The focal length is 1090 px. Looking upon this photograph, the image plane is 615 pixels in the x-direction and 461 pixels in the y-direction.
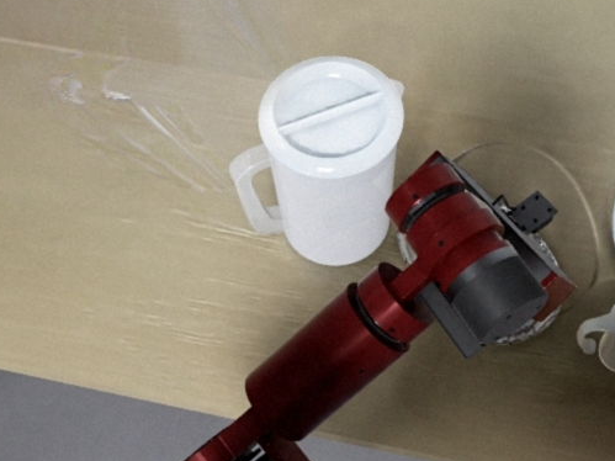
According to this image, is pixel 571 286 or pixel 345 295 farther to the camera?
pixel 571 286

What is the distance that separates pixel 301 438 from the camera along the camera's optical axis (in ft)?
2.662

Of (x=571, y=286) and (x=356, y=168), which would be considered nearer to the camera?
(x=571, y=286)

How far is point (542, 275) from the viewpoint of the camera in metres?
0.860

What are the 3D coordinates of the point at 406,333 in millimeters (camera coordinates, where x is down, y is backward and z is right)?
(72, -761, 69)

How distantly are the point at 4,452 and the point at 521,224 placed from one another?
1237 mm

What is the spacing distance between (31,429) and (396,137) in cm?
114.5

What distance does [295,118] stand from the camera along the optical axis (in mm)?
1021

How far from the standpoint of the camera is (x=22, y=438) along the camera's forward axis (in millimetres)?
1893

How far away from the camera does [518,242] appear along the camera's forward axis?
87.3 cm

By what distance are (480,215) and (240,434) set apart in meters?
0.245

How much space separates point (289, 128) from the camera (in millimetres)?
1007

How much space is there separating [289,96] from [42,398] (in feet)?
3.558

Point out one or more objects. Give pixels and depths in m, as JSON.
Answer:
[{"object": "pitcher lid", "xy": [355, 118], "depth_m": 1.017}]

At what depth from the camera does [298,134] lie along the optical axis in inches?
39.86

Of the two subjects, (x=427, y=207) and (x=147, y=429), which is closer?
(x=427, y=207)

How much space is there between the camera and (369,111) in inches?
40.16

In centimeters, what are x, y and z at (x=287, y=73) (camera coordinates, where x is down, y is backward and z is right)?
(-14.8, -103.3, -1.9)
